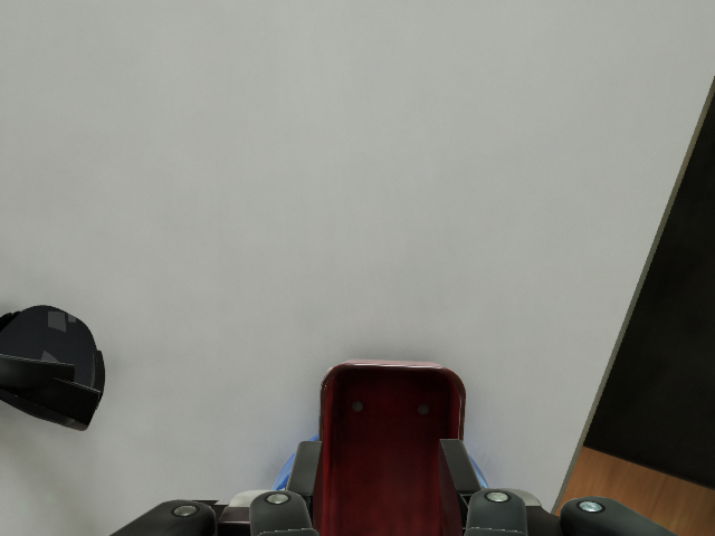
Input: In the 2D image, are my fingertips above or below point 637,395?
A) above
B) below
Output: B
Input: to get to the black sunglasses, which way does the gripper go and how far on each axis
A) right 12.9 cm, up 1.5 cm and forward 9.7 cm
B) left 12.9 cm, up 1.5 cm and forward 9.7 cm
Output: B
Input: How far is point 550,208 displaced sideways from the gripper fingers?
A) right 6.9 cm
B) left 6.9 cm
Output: A
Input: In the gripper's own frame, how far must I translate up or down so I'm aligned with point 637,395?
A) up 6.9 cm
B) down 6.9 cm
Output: B
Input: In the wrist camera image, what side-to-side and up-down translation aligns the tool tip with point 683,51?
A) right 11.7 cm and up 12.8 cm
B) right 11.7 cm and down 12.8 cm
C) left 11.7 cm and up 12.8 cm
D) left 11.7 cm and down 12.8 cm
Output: A
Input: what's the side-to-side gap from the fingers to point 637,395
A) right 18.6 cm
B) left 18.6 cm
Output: A
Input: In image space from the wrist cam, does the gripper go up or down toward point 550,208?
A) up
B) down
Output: A
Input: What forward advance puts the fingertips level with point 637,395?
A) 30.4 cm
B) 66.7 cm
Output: A
